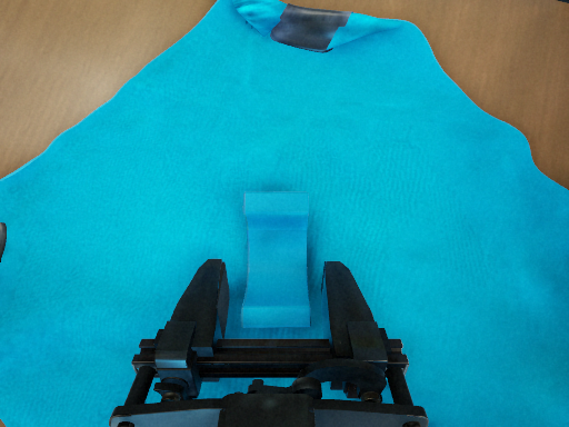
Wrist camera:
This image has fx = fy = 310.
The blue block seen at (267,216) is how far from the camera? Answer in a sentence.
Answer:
Looking through the camera, the blue block seen at (267,216) is about 6 in away.
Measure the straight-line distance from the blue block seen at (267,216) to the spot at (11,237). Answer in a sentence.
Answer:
A straight line from the blue block seen at (267,216) to the spot at (11,237) would be 6 in long.
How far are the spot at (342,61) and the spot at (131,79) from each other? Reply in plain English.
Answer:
Straight-line distance, the spot at (342,61) to the spot at (131,79): 5 in.
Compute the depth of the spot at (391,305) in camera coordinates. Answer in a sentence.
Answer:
The spot at (391,305) is at a depth of 6 in.
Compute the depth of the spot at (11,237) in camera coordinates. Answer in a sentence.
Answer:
Along the camera's viewing axis, the spot at (11,237) is 6 in out.
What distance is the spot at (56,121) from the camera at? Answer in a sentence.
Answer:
The spot at (56,121) lies at roughly 7 in from the camera.
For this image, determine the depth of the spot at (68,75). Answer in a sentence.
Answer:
The range from the camera to the spot at (68,75) is 7 in.
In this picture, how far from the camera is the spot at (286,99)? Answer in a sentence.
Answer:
Along the camera's viewing axis, the spot at (286,99) is 7 in out.
